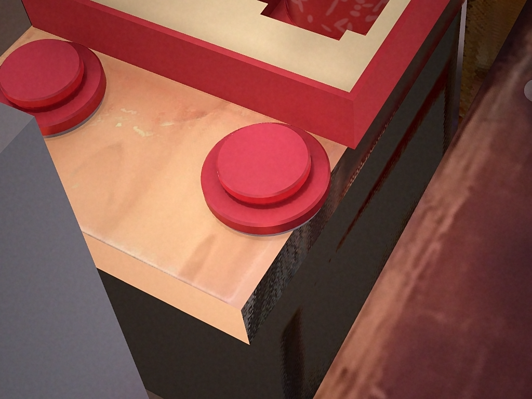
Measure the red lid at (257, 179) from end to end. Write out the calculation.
True span: about 9.5 cm
Edges: (200, 179), (330, 179)
Span in pixels = 330 - 200 = 130 px
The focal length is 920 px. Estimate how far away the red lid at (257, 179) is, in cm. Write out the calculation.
Depth = focal length * true span / span in pixels = 920 * 9.5 / 130 = 67.2 cm
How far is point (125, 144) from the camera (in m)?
0.725
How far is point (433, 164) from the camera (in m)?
1.041
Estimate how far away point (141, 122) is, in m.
0.737
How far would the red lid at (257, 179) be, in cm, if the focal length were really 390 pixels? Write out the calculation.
Depth = focal length * true span / span in pixels = 390 * 9.5 / 130 = 28.5 cm
